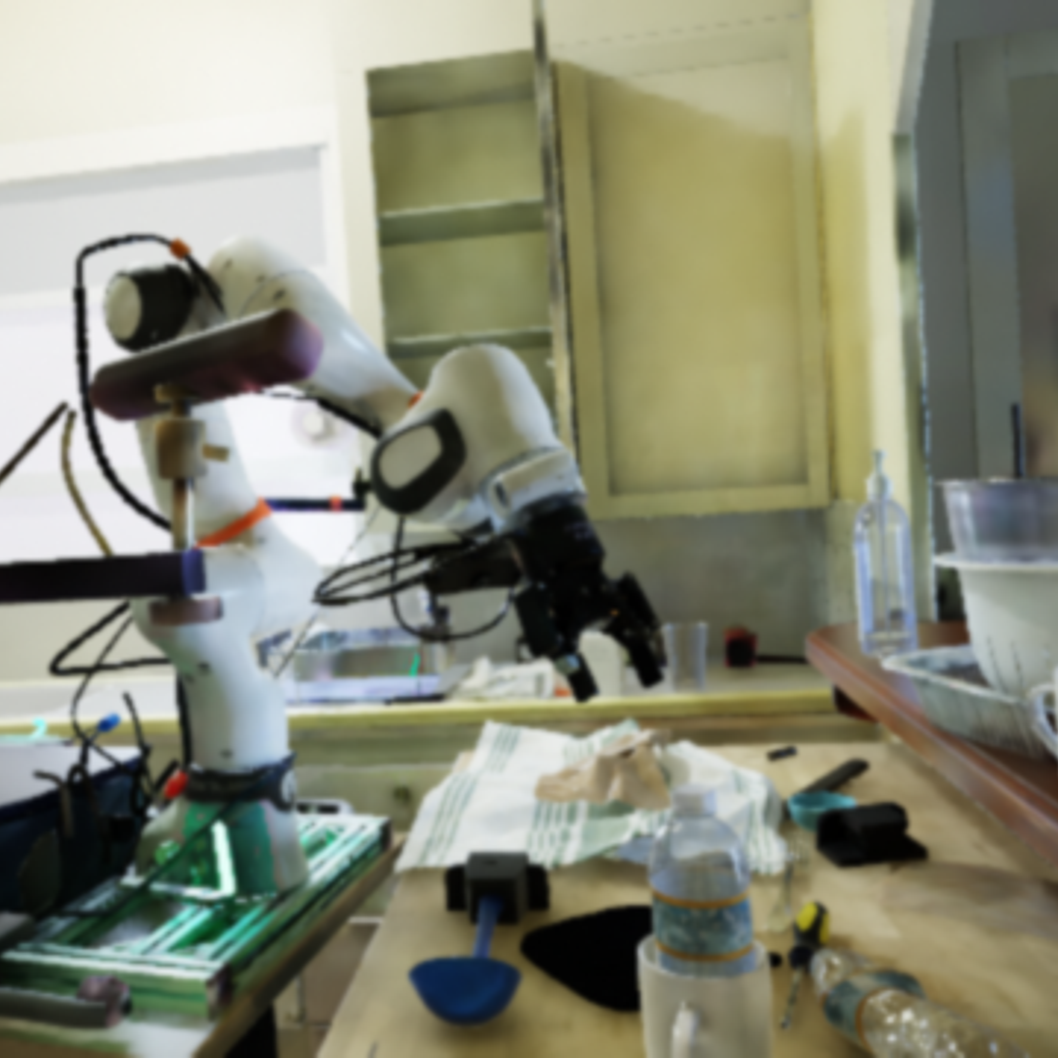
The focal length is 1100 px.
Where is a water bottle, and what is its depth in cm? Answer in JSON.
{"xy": [709, 889], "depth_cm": 68.1}
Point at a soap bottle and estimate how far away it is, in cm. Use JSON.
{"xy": [889, 536], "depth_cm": 138.9}
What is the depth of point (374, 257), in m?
2.323
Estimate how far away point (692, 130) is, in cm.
221.2
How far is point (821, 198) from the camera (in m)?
2.180
